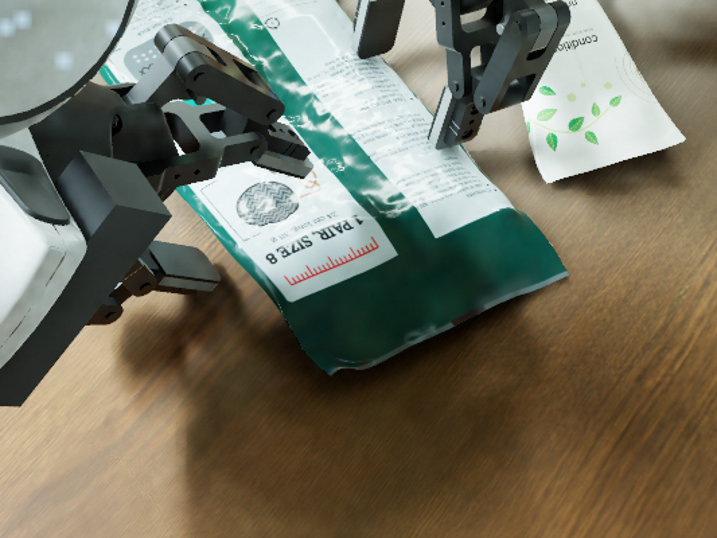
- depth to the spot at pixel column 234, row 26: 0.683 meters
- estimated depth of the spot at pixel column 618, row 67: 0.673 meters
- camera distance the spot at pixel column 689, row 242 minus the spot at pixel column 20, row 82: 0.338 meters
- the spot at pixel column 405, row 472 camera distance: 0.564 meters
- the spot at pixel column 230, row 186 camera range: 0.629 meters
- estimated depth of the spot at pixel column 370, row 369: 0.592 meters
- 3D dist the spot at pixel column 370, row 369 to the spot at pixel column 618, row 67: 0.207 meters
